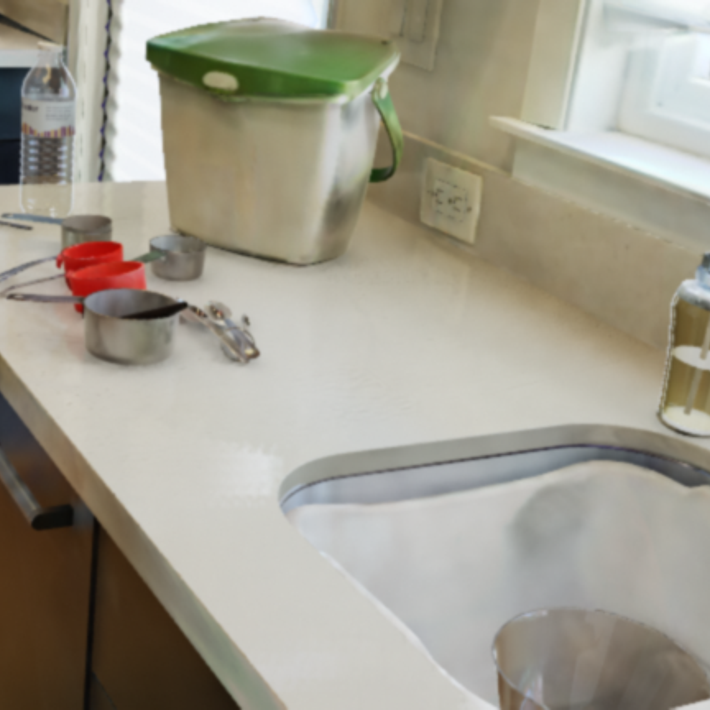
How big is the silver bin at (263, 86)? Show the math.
Actual size ≈ 27.2 cm
Edge pixels: (162, 146), (402, 137)
Size in the image = sqrt((402 - 162)^2 + (146 - 137)^2) = 240 px
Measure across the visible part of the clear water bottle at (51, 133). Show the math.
Actual size ≈ 6.2 cm
Edge pixels: (21, 133), (75, 134)
Size in the image = sqrt((75 - 21)^2 + (134 - 133)^2) = 54 px
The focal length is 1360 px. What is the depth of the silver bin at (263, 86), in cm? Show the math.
Distance = focal length * actual size / size in the image = 1360 * 27.2 / 240 = 154.1 cm
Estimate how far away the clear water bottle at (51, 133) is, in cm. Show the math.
Distance = focal length * actual size / size in the image = 1360 * 6.2 / 54 = 156.1 cm
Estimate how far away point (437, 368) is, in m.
1.240
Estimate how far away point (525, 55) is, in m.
1.514
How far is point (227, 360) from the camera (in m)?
1.220
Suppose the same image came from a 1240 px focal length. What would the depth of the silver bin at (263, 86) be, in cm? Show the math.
Distance = focal length * actual size / size in the image = 1240 * 27.2 / 240 = 140.5 cm
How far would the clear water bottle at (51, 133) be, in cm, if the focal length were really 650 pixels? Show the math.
Distance = focal length * actual size / size in the image = 650 * 6.2 / 54 = 74.6 cm
